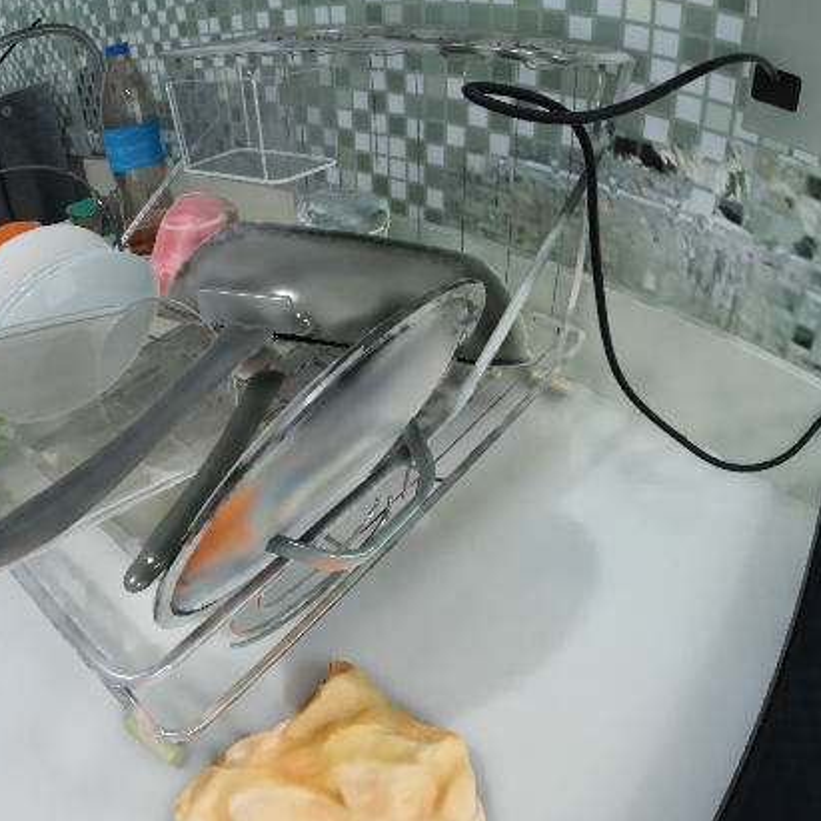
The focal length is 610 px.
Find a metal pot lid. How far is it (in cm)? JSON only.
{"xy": [420, 336], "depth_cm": 19.8}
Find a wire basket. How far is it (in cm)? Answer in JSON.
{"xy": [236, 138], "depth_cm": 39.6}
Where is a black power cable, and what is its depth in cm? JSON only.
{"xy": [544, 116], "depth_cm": 20.2}
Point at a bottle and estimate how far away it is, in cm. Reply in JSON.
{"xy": [122, 98], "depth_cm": 61.3}
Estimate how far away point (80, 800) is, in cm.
28.6
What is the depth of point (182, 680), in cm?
33.9
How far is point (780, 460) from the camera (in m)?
0.35
